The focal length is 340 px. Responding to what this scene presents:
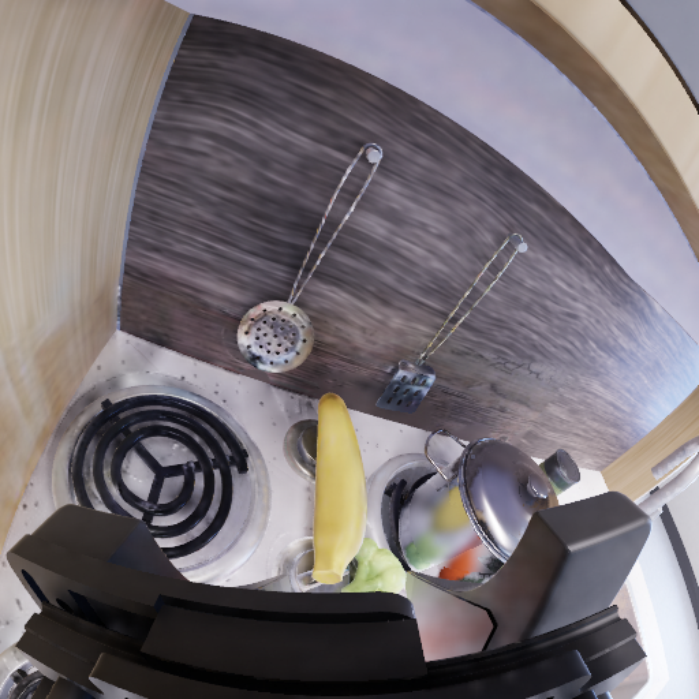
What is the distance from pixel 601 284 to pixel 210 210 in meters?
0.284

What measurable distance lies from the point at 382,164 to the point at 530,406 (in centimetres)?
26.5

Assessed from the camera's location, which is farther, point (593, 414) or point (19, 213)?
point (593, 414)

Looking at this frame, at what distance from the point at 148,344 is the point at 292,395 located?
12.4 centimetres

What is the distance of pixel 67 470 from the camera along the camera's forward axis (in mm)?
134

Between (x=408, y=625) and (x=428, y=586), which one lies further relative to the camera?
(x=428, y=586)

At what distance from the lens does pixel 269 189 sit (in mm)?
174

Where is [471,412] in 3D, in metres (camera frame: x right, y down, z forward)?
(0.115, 0.060, 0.307)

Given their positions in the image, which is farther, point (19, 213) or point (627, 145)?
point (19, 213)

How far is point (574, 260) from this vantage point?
0.205 meters

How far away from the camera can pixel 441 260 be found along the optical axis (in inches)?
8.15

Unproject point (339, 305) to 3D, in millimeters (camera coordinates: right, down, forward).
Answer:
(-7, -29, 227)

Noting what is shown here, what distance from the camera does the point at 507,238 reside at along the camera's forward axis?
188 mm

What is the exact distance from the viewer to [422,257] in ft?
0.675

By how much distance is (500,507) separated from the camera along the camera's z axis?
15.2 cm

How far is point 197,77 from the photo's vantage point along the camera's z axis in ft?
0.420

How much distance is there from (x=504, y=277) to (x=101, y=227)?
0.253 metres
